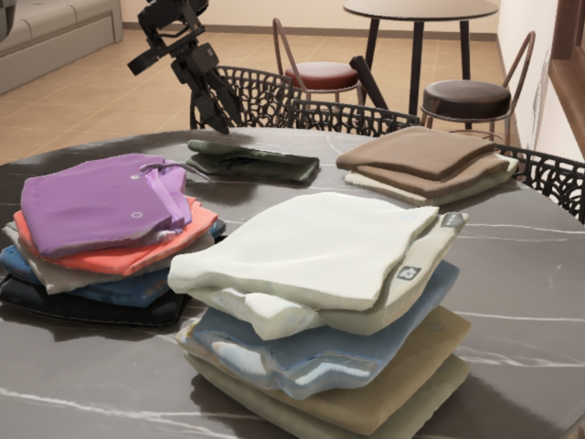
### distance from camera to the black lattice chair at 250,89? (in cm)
223.2 cm

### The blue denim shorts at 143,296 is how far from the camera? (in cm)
98.2 cm

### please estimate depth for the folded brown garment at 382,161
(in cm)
143.1 cm

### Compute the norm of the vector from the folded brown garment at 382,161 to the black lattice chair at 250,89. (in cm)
90.1 cm

